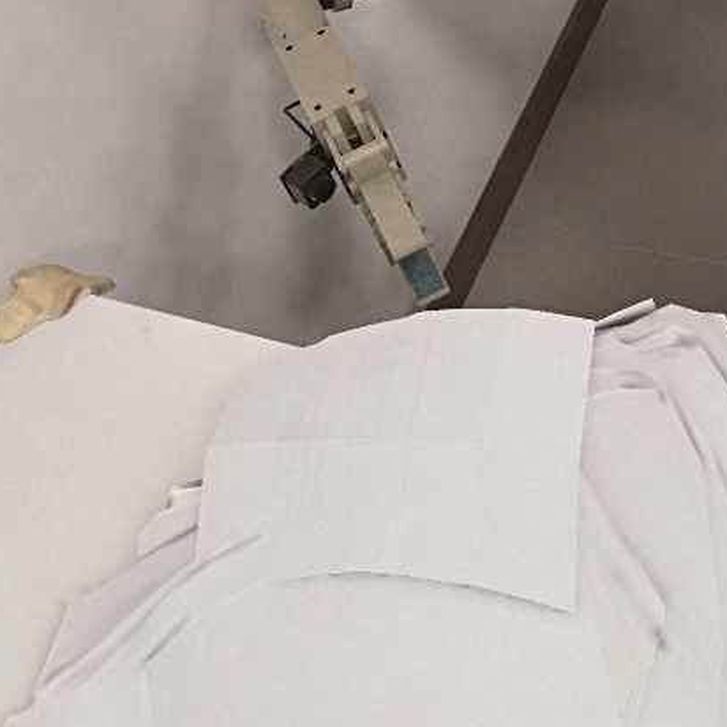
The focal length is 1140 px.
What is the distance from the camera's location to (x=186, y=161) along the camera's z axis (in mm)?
974

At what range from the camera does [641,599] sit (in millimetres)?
518

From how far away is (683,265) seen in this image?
1518 mm

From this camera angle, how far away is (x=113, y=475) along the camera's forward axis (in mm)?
715

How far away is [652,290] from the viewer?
1511mm

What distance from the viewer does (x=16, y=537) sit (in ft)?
2.330

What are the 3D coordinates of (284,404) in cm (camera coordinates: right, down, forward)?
(-4.2, 2.2, 64.4)

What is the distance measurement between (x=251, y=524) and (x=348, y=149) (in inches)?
9.22

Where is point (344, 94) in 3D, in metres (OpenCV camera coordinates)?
(-0.011, -0.167, 0.696)

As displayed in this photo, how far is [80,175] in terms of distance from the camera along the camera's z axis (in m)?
0.866

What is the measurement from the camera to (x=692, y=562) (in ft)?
1.717

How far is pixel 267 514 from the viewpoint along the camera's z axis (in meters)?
0.607

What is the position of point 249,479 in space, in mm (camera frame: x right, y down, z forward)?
(-59, 60, 624)
